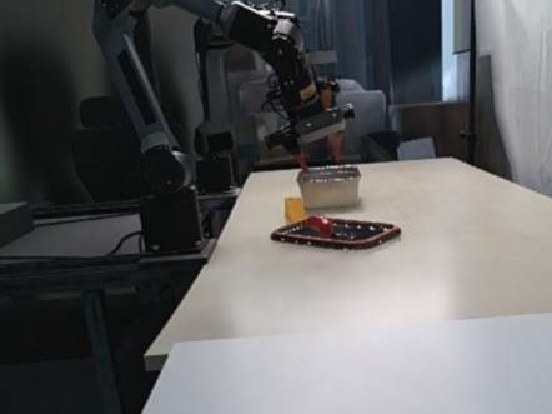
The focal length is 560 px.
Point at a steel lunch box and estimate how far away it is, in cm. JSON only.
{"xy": [330, 190], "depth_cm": 127.2}
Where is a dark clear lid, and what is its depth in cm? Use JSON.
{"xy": [356, 232], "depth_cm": 103.7}
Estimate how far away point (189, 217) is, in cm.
92.2
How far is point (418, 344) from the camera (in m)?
0.567
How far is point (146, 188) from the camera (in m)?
2.482
